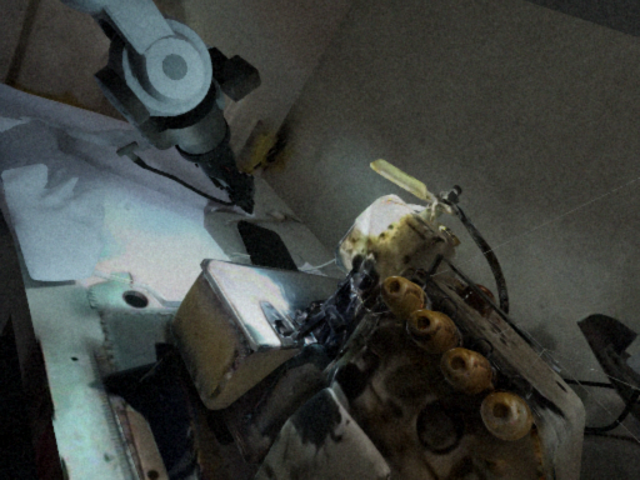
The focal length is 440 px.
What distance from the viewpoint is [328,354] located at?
345 millimetres

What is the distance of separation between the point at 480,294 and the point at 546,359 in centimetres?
5.2

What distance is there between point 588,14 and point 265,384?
0.724 m

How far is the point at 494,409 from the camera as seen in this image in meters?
0.226

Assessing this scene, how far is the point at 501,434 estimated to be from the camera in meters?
0.226

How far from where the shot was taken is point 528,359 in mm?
309

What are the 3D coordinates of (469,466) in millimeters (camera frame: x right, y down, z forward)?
(87, 132, 253)

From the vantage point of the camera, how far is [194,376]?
0.343 metres

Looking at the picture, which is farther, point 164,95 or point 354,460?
point 164,95

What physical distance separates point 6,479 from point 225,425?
82.2 centimetres

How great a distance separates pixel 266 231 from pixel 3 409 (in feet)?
2.533

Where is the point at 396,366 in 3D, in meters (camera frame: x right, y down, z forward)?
(0.052, 0.086, 0.295)

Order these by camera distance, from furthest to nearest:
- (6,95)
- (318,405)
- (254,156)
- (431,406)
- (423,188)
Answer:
(254,156), (6,95), (423,188), (318,405), (431,406)

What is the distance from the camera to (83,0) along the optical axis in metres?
0.346

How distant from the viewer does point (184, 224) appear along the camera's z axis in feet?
1.905

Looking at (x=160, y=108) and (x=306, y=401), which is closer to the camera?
(x=306, y=401)

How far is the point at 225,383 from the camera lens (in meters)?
0.317
